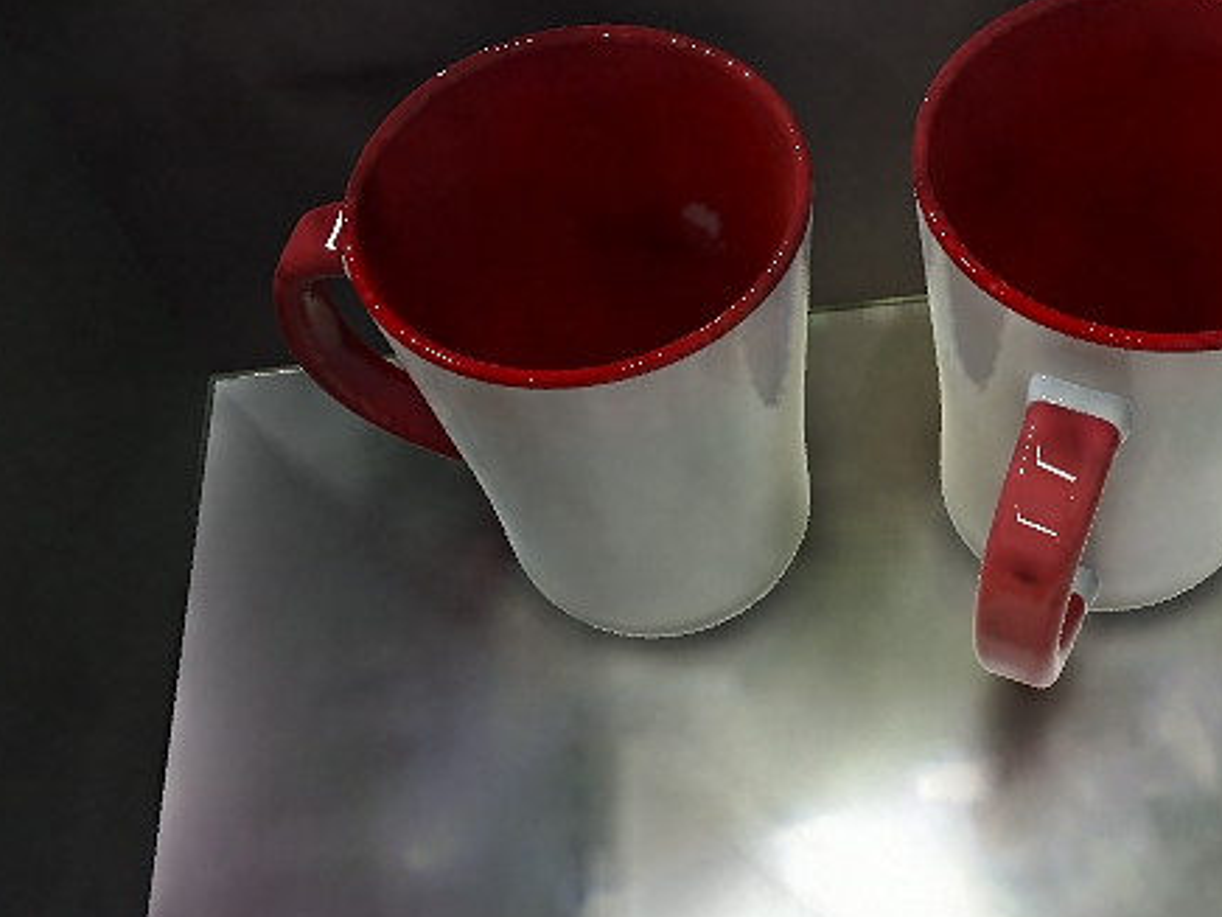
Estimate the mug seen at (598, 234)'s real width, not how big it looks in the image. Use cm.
12 cm
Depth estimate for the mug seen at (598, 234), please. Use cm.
36 cm
